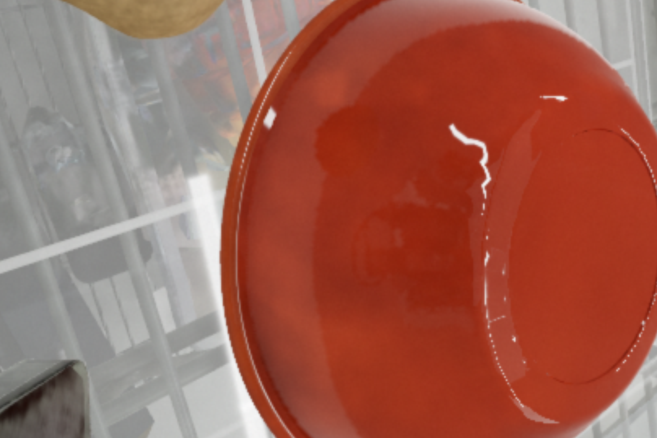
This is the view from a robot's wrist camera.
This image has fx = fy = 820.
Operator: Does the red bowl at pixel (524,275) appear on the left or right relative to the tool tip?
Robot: Right, as far as I can tell.
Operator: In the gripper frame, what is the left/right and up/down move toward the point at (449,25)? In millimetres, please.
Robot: It's 9 millimetres right and 67 millimetres up.
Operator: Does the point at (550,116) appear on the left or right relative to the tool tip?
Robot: Right, as far as I can tell.
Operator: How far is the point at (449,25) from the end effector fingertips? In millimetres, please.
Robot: I'd put it at 115 millimetres.
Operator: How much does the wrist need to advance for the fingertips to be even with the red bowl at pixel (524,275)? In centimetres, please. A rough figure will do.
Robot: 8 centimetres forward.
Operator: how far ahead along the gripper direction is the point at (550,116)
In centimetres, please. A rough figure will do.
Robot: The point at (550,116) is 8 centimetres ahead.
